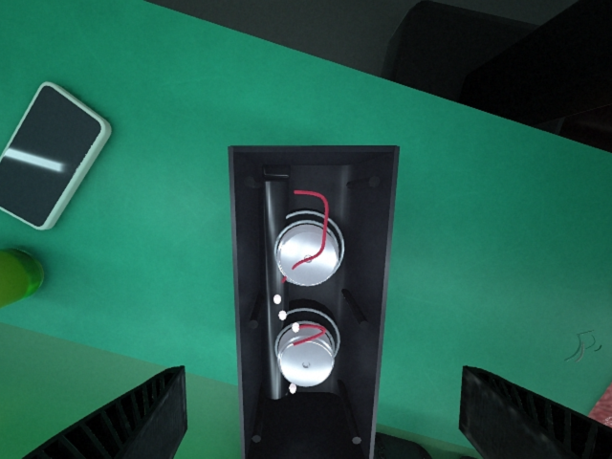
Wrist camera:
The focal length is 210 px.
(1) Can you tell how far the phone seen at 54,159 is from the camera?
Solution: 20.1 cm
(2) Point 426,59 and point 265,426: which of them is farther from the lens?
Solution: point 426,59
(3) How far from the housing seen at 326,342 is the phone seen at 54,159?
Solution: 32.7 cm
(4) Find the distance between the housing seen at 326,342 and the camera.
Solution: 16.1 cm
(5) quick check: point 49,217 or point 296,319 closer to cam?
Solution: point 296,319
(6) How long would a straight line from point 49,217 to point 51,150 be?
Solution: 7.3 cm
